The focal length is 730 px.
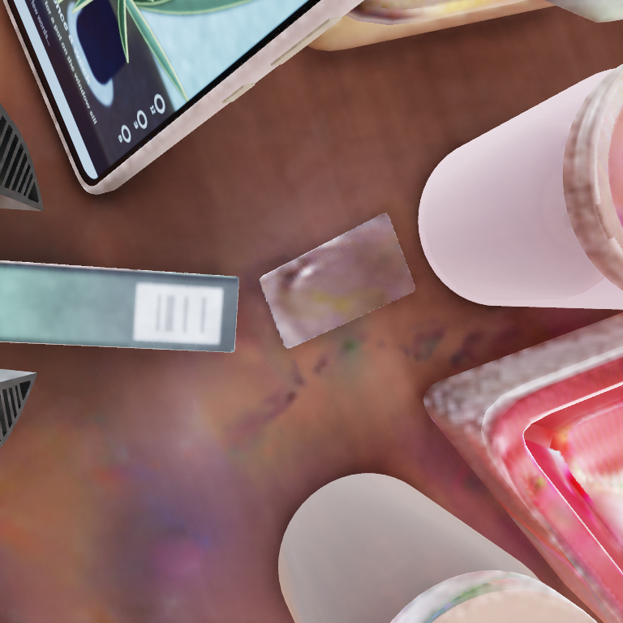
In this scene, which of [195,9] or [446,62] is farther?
[446,62]

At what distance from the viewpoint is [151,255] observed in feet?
0.840

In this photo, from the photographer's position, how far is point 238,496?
263mm

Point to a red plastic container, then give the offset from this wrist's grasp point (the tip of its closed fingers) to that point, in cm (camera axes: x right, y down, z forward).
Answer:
(468, 418), offset (12.3, 3.6, 2.3)

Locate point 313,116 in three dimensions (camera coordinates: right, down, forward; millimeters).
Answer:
(1, -72, 268)

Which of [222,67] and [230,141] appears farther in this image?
[230,141]

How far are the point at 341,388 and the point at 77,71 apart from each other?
140 mm

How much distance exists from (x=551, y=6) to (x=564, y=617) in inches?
8.89

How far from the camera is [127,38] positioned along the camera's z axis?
0.194m

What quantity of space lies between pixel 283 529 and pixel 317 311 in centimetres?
8.1

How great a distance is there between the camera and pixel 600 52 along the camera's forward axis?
0.294 m

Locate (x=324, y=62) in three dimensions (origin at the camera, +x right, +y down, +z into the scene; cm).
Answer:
(0.5, -9.2, 26.9)

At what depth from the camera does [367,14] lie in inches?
6.21

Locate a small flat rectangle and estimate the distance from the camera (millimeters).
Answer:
(332, 268), 268 millimeters

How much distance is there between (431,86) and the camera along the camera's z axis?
10.95 inches

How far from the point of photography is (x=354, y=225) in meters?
0.272

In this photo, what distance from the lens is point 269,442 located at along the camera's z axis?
10.46 inches

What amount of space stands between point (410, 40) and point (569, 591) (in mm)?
227

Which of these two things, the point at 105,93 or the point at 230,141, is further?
the point at 230,141
